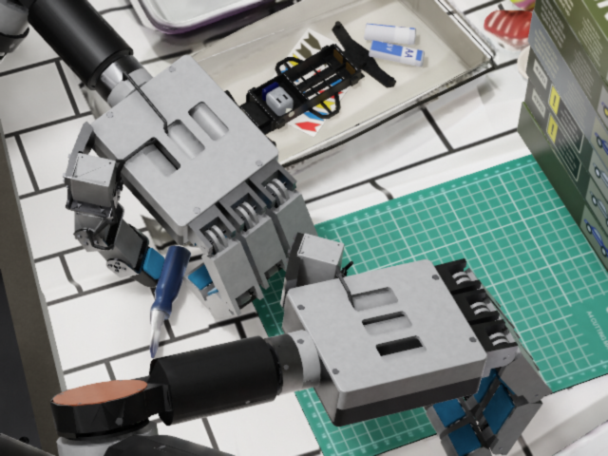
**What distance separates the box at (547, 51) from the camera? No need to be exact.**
approximately 1.9m

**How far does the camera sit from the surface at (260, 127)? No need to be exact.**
approximately 2.1m

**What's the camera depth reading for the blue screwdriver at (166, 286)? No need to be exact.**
approximately 2.0m

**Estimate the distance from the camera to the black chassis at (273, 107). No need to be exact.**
approximately 2.1m

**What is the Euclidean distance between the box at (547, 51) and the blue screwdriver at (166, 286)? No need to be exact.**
approximately 0.4m

